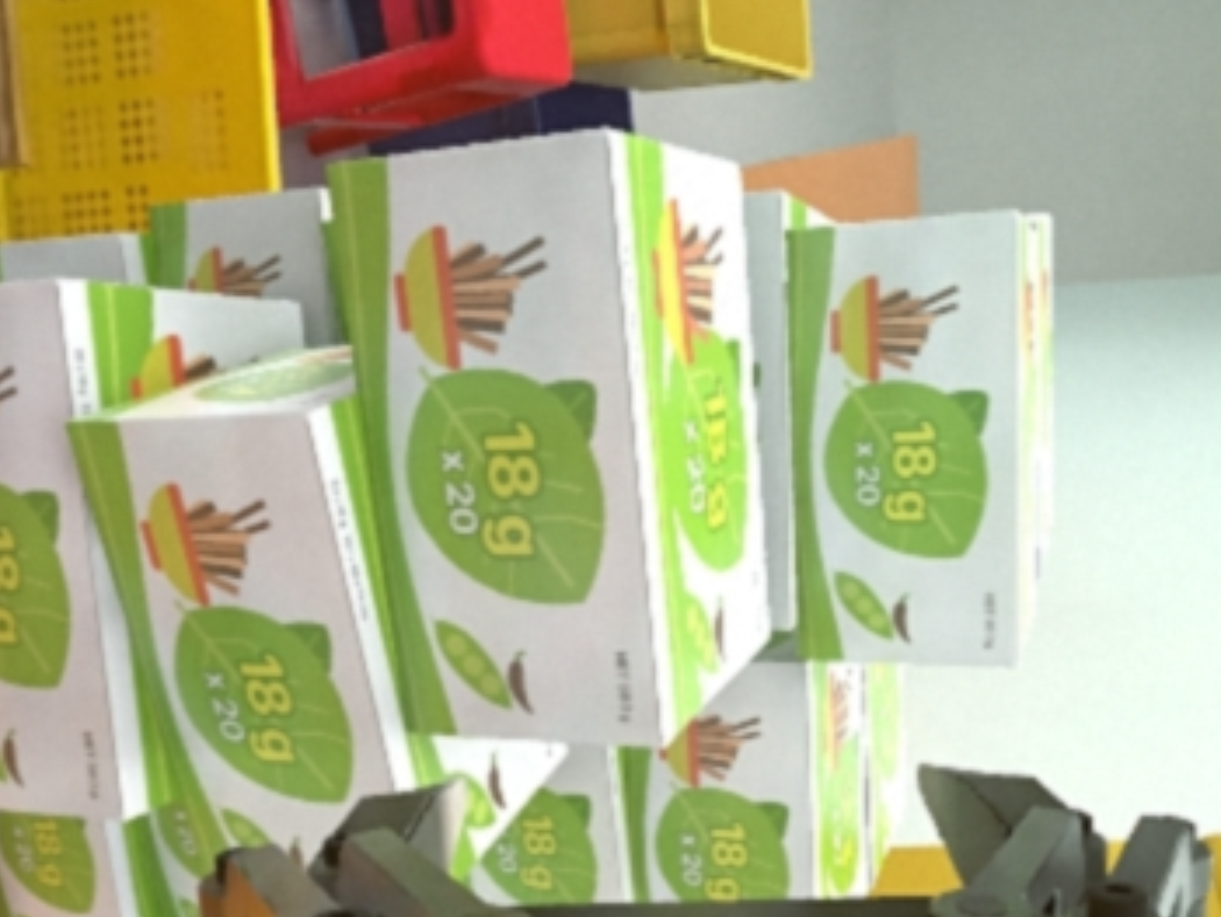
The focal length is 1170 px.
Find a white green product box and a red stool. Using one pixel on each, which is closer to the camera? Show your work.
White green product box: at (497, 434), depth ≈ 27.0 cm
Red stool: at (490, 22), depth ≈ 133.3 cm
Comparison: 27.0 < 133.3
Closer: white green product box
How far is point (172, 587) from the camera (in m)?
0.295
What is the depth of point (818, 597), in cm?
38.5
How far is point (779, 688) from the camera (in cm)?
40.8
